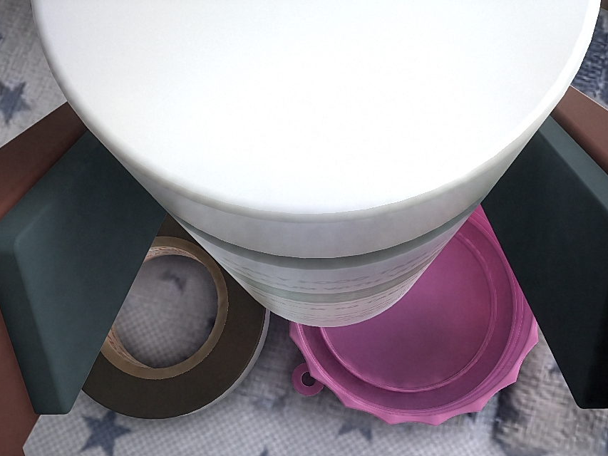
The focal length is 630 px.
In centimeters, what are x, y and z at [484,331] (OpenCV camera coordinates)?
(5.3, 3.0, 18.2)

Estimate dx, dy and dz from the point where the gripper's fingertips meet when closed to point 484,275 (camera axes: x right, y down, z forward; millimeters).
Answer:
(51, 34, 78)

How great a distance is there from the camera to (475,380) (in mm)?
179

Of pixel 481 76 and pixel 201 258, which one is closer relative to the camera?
pixel 481 76

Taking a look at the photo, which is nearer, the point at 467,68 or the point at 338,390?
the point at 467,68

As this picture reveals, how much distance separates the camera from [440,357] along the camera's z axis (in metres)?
0.182

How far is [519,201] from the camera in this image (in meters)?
0.076

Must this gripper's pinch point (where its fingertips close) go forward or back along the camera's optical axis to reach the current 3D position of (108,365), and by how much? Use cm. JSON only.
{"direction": "forward", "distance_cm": 6.7}

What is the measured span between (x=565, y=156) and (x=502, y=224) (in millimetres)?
22

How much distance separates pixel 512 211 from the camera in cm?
7.8

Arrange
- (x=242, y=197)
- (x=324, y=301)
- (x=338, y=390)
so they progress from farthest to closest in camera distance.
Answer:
(x=338, y=390) > (x=324, y=301) > (x=242, y=197)

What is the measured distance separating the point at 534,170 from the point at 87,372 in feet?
0.174

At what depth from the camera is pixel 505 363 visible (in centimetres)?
16.9

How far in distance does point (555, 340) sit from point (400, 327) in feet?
0.400

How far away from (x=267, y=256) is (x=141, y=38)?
0.025 meters

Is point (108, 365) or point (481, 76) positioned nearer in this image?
point (481, 76)

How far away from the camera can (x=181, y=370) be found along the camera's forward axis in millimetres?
174

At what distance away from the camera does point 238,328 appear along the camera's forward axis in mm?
175

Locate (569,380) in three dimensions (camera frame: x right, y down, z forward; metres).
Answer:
(0.026, 0.015, 0.060)

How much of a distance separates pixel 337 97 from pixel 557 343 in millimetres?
35

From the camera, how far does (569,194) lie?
0.196 ft

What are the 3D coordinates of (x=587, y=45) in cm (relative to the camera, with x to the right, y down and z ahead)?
(2.3, -1.5, 5.0)

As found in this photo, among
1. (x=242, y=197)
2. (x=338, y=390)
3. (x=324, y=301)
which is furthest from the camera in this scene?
(x=338, y=390)

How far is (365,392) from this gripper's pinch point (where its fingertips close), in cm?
10.0

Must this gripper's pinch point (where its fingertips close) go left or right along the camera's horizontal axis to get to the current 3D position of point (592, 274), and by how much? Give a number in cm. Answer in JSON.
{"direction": "right", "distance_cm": 2.2}

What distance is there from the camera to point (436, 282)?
187 mm
